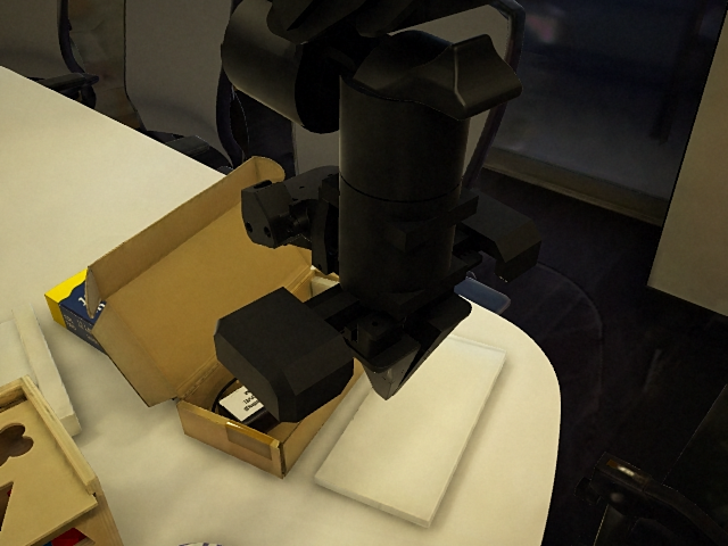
[INFO] less depth (the white slab at column 423, row 423 vs the spot at column 38, row 527): spot at column 38, row 527
[INFO] closer to camera (the spot at column 626, row 317 vs the spot at column 13, row 224): spot at column 13, row 224
[INFO] camera distance the spot at column 418, row 405 minus the spot at column 16, row 519 (m): 0.235
[INFO] sensor-to-spot at column 722, row 142 distance (m): 1.760
[INFO] the spot at column 123, row 519 z distance from camera (m): 0.606
[INFO] Euclidean distance the white slab at column 423, row 423 to the spot at column 16, row 519 (m): 0.367
